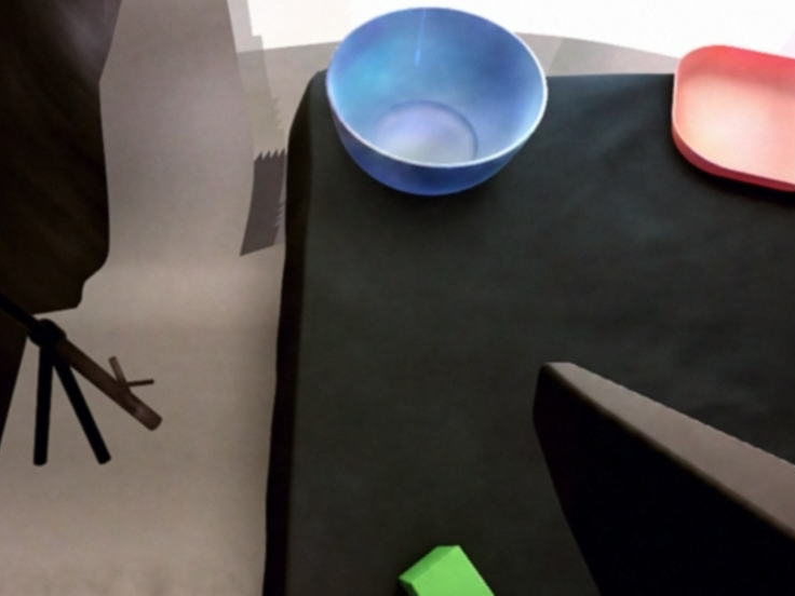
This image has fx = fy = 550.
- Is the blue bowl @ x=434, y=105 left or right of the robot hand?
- Easy: right.
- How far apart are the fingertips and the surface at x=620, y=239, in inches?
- That's about 15.4 inches.
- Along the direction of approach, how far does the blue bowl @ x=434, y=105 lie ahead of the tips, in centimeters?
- Still 39.6 centimeters.
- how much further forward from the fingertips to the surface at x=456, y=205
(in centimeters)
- 33.5 centimeters from the fingertips.
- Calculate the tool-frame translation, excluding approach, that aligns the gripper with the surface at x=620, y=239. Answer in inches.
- To line the gripper up with the surface at x=620, y=239 in its own frame, it should move 8.9 inches to the right and 2.7 inches down.
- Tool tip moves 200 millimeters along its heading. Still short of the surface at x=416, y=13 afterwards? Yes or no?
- Yes
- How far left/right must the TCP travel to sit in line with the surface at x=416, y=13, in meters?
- Roughly 0.078 meters to the right for the surface at x=416, y=13.
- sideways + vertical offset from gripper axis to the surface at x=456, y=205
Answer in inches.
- The in-plane displacement from the gripper axis to the surface at x=456, y=205 amounts to 4.3 inches to the right and 2.0 inches down.
